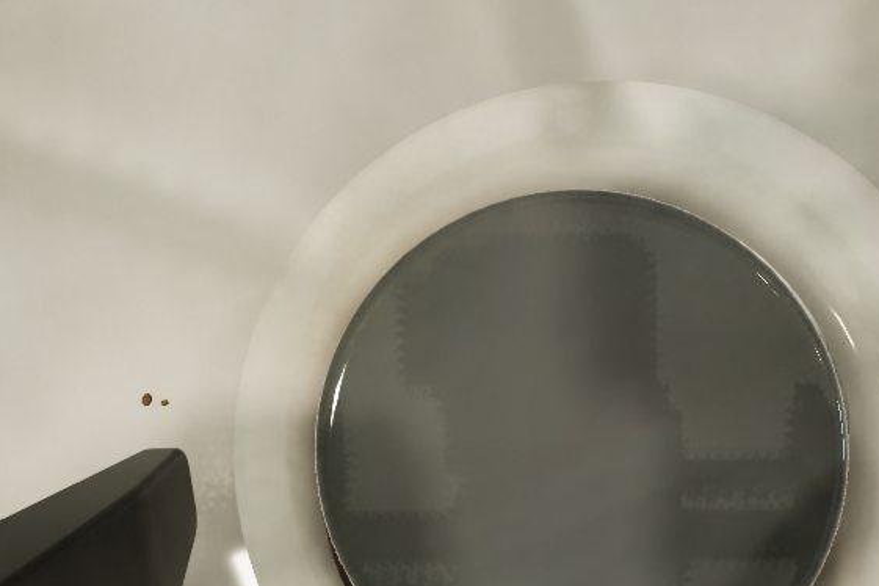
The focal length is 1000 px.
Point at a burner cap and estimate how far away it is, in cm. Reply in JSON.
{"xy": [494, 458], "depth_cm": 12.5}
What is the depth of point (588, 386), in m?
0.124
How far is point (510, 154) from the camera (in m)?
0.140
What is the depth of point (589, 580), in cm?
12.5
